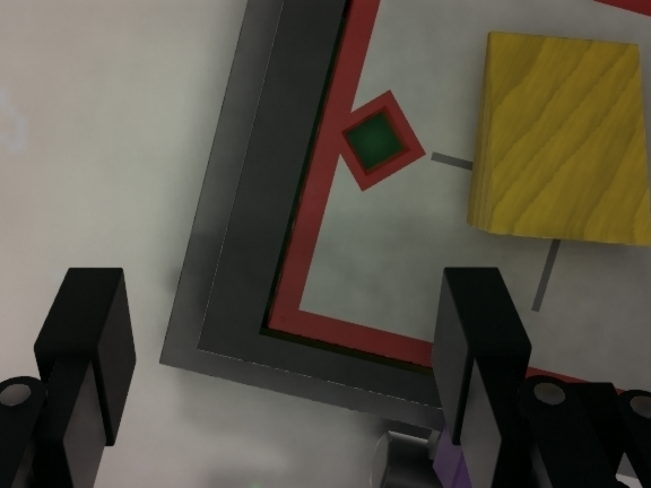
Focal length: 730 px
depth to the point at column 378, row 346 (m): 0.14
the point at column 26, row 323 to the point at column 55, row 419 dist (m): 0.11
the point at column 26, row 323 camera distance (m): 0.18
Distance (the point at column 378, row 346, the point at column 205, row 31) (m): 0.09
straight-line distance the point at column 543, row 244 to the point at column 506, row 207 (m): 0.02
